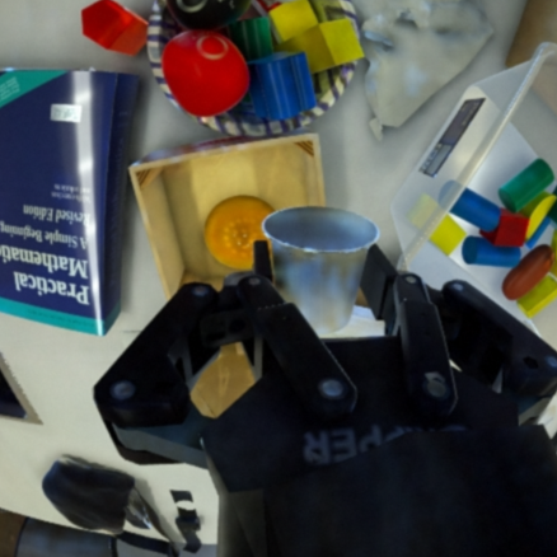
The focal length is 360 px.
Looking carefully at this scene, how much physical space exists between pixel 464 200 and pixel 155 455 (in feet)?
1.00

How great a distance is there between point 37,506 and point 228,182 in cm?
94.7

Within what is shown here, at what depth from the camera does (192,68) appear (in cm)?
17.6

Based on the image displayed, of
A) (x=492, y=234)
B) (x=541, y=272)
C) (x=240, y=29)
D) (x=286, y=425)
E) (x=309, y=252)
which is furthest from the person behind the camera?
(x=541, y=272)

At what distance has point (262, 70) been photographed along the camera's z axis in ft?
0.64

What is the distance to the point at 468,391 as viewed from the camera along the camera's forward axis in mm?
84

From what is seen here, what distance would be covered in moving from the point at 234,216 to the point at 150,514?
633 millimetres

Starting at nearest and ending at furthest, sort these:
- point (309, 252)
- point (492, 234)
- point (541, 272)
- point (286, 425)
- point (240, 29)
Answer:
point (286, 425)
point (309, 252)
point (240, 29)
point (492, 234)
point (541, 272)

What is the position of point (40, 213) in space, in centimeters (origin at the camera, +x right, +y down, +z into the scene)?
(-19.6, -5.5, 24.5)

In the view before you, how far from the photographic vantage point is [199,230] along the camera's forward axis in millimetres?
312

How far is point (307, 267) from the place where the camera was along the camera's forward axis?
0.459 ft

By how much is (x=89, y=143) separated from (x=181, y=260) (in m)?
0.14

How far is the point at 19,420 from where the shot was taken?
0.45m

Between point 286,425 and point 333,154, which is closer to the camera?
point 286,425

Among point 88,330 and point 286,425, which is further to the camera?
point 88,330

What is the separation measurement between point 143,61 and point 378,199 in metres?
0.24

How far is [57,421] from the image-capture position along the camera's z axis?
446 millimetres

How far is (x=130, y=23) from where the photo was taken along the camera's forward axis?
0.17 meters

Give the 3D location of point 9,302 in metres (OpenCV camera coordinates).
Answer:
(-0.267, 0.024, 0.284)

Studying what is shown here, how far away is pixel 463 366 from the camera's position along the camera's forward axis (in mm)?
121

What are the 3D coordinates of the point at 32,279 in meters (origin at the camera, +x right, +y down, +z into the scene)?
(-0.226, 0.001, 0.274)

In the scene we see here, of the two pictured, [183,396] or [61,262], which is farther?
[61,262]

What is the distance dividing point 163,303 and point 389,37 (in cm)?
32.9
